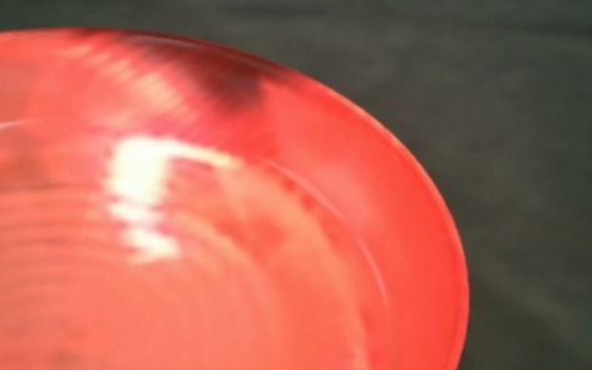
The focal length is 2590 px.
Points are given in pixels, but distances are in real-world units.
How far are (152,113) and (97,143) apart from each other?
1.5 centimetres

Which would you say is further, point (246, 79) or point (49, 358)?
point (246, 79)

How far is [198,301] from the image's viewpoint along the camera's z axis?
59.0 centimetres

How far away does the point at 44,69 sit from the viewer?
63.6 centimetres

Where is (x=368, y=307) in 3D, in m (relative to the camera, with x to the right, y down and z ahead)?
(0.016, 0.028, 0.587)

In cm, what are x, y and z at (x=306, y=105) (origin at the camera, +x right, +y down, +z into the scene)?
(0.3, -1.9, 62.0)

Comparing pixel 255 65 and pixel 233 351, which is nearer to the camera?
pixel 233 351

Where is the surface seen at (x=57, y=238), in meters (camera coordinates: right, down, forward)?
(-0.056, 0.013, 0.606)

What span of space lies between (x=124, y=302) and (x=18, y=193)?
4.7 cm

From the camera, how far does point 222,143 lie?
629 millimetres

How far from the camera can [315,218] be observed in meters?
0.610

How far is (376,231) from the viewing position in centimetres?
60.0

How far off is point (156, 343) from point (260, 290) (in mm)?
29

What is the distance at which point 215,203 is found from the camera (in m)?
0.615

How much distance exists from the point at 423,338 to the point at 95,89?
0.117 metres

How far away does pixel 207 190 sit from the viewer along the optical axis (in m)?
0.619

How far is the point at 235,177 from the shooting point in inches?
24.49

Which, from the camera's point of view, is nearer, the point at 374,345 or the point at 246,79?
the point at 374,345

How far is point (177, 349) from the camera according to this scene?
1.897 feet

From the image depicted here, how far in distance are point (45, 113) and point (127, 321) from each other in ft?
0.243
